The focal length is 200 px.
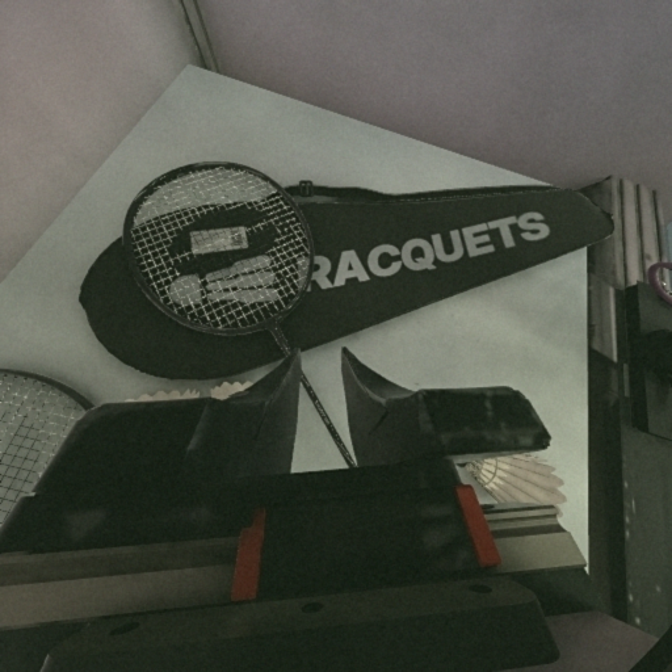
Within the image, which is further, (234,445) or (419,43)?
(419,43)

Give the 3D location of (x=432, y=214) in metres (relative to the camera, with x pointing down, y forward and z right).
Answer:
(-0.175, 0.286, 0.139)

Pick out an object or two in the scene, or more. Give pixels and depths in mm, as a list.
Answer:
- black badminton racket (146, 192): 247 mm
- black racket bag (499, 226): 289 mm

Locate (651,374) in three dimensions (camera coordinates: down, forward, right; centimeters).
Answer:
(4.7, 24.2, 38.5)

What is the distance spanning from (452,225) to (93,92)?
0.504 meters

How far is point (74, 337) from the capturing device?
0.222 m

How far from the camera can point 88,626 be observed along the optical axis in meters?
0.022

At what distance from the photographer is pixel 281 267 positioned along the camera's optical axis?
0.246 meters

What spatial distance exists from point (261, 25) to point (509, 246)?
0.506 meters

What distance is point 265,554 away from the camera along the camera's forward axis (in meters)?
0.023

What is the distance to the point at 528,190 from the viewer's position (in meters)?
0.309

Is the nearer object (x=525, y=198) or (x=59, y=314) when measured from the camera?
(x=59, y=314)

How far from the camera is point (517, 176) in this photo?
0.323 m

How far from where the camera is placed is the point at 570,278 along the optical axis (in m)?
0.283

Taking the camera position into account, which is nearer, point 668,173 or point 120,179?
point 120,179

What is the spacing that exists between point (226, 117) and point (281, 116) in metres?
0.086

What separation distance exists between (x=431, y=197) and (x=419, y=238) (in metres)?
0.079

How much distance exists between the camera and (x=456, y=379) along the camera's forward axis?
238 mm
